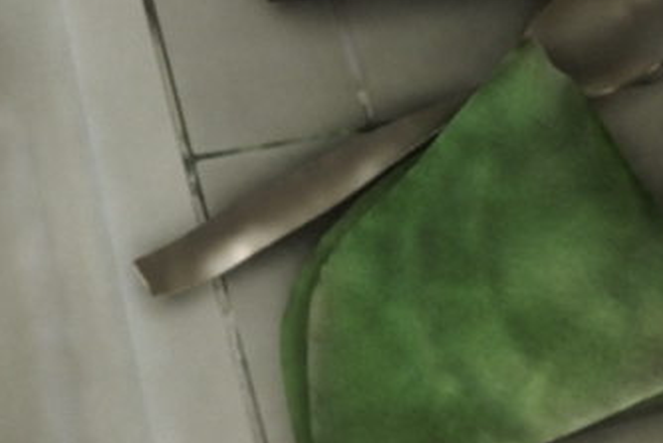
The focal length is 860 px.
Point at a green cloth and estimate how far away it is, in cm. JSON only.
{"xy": [403, 362], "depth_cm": 24.5}
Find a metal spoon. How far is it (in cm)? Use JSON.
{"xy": [596, 36], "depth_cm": 29.1}
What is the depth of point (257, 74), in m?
0.275
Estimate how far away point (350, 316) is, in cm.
24.6
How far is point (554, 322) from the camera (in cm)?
24.3
